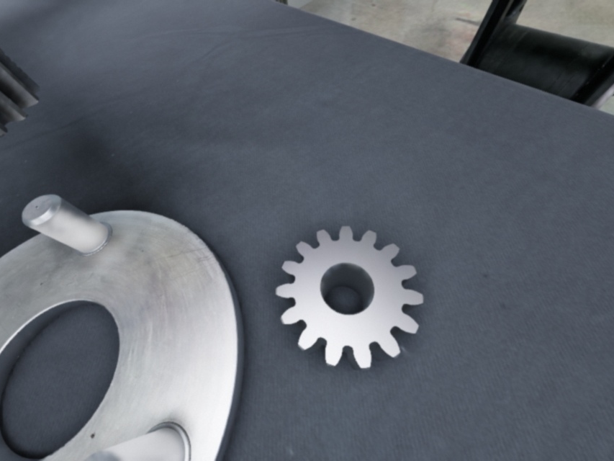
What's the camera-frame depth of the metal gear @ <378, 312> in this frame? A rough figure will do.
Approx. 7 centimeters
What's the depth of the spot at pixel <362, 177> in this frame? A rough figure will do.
Approx. 13 centimeters
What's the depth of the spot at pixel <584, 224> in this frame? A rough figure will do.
Approx. 10 centimeters
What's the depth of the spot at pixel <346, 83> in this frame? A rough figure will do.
Approx. 16 centimeters
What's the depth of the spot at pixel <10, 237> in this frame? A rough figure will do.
Approx. 12 centimeters
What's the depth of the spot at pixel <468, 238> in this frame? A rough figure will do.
Approx. 11 centimeters
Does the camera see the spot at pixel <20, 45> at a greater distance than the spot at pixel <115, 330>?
Yes
